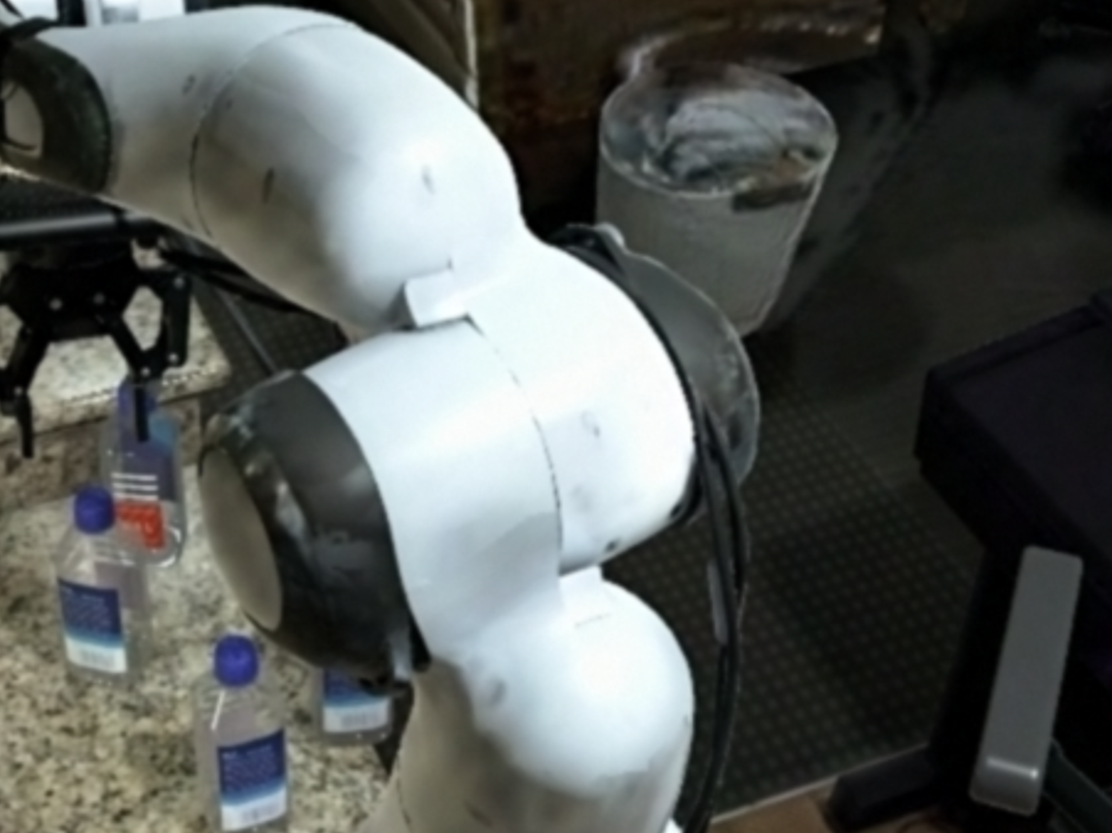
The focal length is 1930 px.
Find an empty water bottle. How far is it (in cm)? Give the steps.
Position in the image: (255, 762)
Opposite edges: (195, 757), (287, 749)
Size in pixels = √((287 - 195)² + (757 - 749)²) = 92 px
Actual size ≈ 6.9 cm
Depth = focal length · actual size / size in pixels = 1930 · 6.9 / 92 = 144.8 cm
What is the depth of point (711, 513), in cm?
70.8
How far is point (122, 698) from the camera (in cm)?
152.0
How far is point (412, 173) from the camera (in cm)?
69.6
